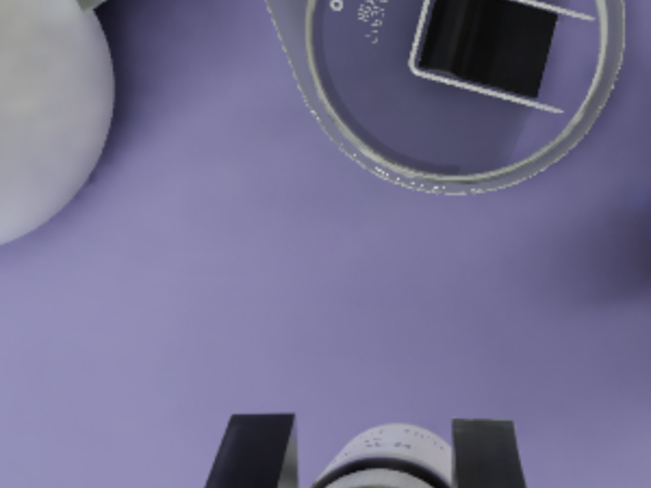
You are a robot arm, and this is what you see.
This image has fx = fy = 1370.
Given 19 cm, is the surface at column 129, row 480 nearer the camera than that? no
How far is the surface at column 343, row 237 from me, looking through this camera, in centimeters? 35.7
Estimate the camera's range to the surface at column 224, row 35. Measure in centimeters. 36.3
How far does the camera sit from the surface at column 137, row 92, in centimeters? 36.4
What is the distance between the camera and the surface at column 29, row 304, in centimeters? 36.5
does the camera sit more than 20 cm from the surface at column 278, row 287 yes
